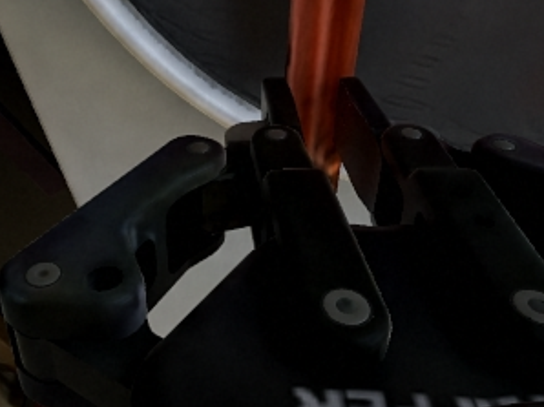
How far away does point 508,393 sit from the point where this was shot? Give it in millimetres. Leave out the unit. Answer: 75
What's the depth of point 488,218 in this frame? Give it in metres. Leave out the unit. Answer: 0.094
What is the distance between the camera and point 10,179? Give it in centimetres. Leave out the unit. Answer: 129.1
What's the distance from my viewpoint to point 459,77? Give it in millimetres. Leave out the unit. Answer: 243
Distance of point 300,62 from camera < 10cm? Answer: No.
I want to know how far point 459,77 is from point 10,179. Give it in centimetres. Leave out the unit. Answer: 129.7
